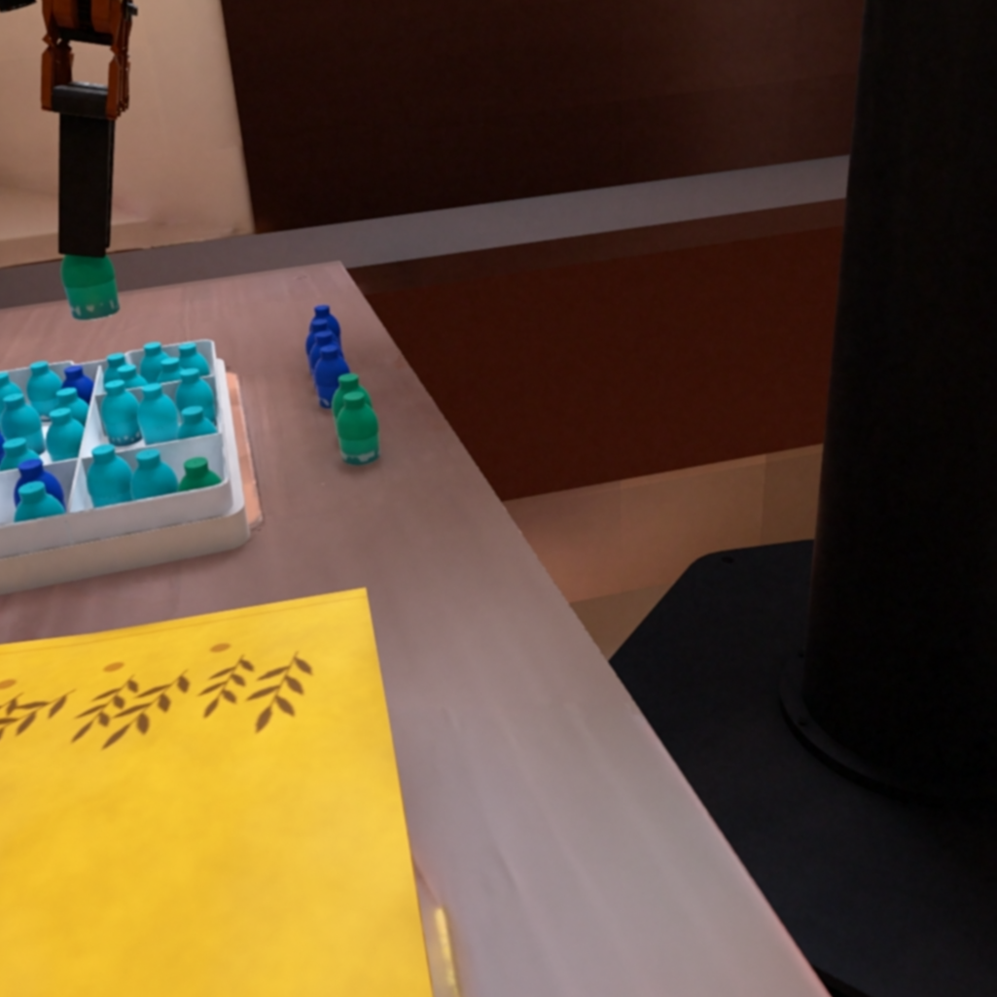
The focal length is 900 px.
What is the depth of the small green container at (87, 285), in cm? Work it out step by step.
True span ≈ 2.4 cm
Edge pixels: (65, 289), (115, 282)
Apparent span = √((115 − 65)² + (289 − 282)²) = 50 px
Distance = focal length × true span ÷ apparent span = 900 × 2.4 ÷ 50 = 43.2 cm
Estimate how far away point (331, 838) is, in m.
0.19
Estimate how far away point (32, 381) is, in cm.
63.8
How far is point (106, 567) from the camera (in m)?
0.45
